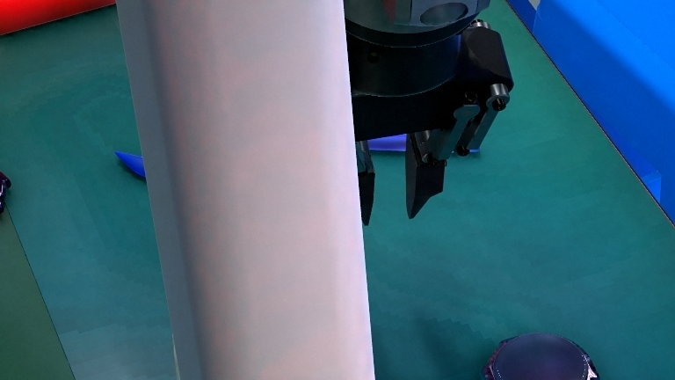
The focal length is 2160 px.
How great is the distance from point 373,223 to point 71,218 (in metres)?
0.148

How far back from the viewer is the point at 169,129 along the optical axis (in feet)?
1.632

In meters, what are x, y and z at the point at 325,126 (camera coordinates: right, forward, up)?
(-0.003, 0.504, 0.015)

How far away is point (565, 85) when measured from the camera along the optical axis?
1.116 metres

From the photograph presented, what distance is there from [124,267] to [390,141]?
150 mm

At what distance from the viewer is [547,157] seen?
107.5 cm

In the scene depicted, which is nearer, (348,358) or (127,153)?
(348,358)

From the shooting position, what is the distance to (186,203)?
0.511 m

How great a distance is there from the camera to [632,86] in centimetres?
161.4

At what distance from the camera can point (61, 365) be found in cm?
98.4

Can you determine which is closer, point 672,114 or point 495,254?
point 495,254

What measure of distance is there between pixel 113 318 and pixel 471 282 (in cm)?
16.8

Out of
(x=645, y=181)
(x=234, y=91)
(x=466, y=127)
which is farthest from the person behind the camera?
(x=645, y=181)

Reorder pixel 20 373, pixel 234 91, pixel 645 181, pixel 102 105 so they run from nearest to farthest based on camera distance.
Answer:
1. pixel 234 91
2. pixel 20 373
3. pixel 102 105
4. pixel 645 181

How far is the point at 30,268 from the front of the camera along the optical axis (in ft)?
3.392

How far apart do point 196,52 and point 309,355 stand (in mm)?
105

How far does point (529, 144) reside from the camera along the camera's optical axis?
108.3cm

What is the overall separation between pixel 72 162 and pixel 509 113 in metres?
0.224

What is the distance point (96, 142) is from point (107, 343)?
0.477ft

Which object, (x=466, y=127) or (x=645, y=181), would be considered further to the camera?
(x=645, y=181)

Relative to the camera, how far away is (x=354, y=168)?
1.717ft

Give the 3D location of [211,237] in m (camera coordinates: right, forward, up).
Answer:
(-0.030, 0.515, -0.011)

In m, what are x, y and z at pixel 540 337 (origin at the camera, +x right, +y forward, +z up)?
(0.090, 0.962, -0.066)
